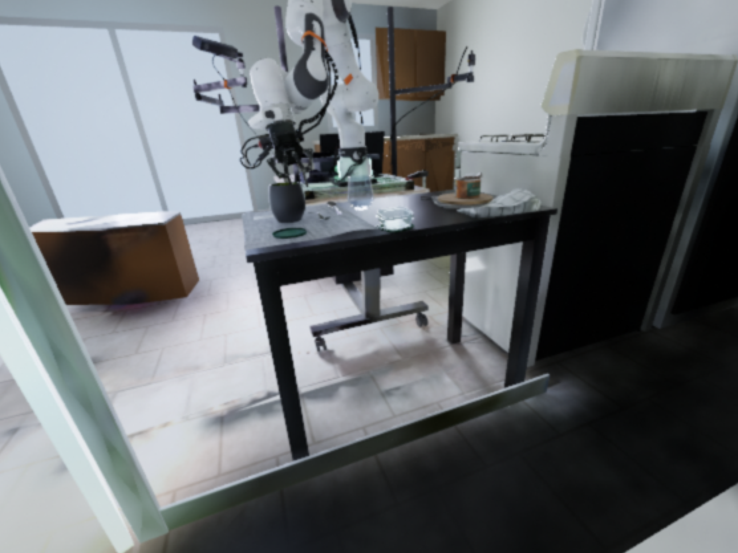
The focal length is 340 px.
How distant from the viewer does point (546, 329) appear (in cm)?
143.8

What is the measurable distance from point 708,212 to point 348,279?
1773 millimetres

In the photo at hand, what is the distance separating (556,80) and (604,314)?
1.03 m

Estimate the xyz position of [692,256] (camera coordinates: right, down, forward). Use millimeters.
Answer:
(1465, -90, 1505)

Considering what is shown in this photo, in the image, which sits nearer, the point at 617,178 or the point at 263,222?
the point at 263,222

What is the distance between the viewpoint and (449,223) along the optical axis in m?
0.93

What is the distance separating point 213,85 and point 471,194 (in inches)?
39.77

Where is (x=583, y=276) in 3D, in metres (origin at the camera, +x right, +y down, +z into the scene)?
(0.892, 0.000, 1.394)

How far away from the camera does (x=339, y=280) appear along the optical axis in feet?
7.07

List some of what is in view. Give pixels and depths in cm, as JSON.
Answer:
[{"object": "clear stemless glass", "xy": [363, 190], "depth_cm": 110.8}, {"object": "white checked towel", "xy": [514, 204], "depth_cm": 97.9}, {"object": "dark mug", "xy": [292, 195], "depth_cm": 98.9}, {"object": "grey woven placemat", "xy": [316, 228], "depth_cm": 94.9}, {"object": "small food container", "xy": [392, 214], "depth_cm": 95.9}]

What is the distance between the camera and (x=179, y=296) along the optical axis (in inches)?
93.54

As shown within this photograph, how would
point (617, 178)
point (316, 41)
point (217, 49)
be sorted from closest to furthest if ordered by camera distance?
point (316, 41) → point (217, 49) → point (617, 178)

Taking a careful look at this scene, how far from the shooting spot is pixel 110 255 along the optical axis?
7.237 feet

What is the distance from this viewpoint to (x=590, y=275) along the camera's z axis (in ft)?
4.61

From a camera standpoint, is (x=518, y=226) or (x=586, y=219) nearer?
(x=518, y=226)

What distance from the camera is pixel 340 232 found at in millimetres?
878

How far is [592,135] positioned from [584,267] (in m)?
0.51

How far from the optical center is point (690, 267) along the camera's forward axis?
4.974 ft
